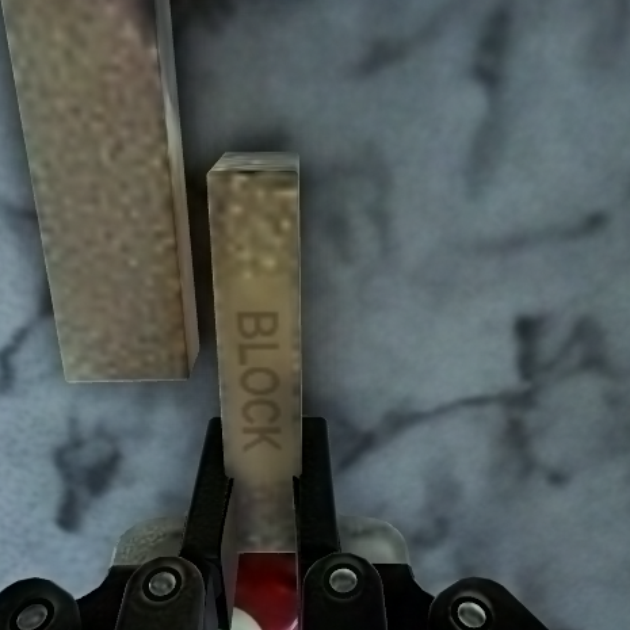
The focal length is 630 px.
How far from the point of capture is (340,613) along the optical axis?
3.66 inches

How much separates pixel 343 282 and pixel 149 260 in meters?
0.041

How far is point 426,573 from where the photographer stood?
0.162 meters

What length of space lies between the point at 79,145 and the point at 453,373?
0.292ft

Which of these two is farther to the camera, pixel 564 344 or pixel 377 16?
pixel 564 344

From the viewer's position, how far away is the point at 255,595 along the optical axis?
0.505 ft

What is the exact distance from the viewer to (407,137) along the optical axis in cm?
12.2

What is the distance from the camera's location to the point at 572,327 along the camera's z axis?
0.138 meters

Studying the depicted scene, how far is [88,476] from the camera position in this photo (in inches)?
5.88

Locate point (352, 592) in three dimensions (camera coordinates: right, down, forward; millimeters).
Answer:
(6, 41, 96)

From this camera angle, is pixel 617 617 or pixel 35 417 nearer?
pixel 35 417

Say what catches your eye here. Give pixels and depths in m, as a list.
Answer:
- wooden block (243, 237): 0.103 m

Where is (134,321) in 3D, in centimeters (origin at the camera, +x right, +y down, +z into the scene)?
(-3.4, 0.1, 11.9)

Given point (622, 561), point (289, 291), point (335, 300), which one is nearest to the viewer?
point (289, 291)

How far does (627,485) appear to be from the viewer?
15.3 centimetres

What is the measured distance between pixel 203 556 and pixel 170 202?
2.38 inches

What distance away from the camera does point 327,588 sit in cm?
9.6

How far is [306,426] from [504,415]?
0.152 ft
